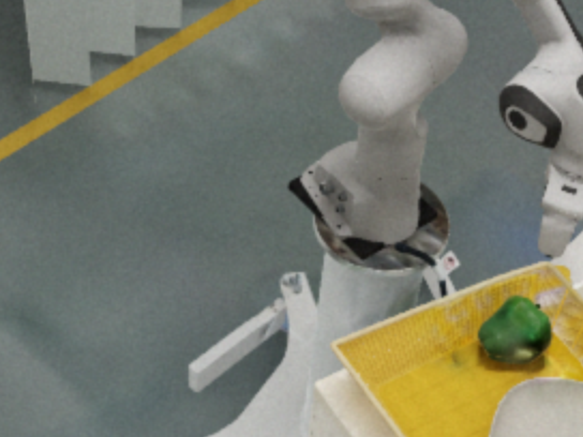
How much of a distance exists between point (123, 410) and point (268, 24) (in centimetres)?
137.5

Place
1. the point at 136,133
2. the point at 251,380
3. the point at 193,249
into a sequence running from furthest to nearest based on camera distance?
the point at 136,133 → the point at 193,249 → the point at 251,380

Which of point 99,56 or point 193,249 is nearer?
point 193,249

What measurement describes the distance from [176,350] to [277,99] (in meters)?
0.887

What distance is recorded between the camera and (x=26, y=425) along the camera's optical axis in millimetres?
2801

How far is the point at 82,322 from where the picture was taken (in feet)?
9.829

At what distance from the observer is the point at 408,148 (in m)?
2.047

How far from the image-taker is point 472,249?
3230mm

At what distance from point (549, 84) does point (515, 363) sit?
1.372 ft

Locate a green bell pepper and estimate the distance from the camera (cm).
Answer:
(498, 337), 159.9 cm

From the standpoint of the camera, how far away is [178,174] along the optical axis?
3334 millimetres

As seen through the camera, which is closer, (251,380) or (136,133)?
(251,380)

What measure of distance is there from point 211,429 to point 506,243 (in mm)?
929

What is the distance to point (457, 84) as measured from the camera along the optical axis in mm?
3650

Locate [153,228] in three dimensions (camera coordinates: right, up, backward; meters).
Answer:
(-0.336, -0.024, -3.205)

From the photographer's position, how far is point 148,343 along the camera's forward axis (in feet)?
9.734

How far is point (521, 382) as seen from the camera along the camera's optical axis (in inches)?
62.17

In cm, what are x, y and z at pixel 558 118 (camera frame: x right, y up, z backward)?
(37.2, 13.9, -179.0)
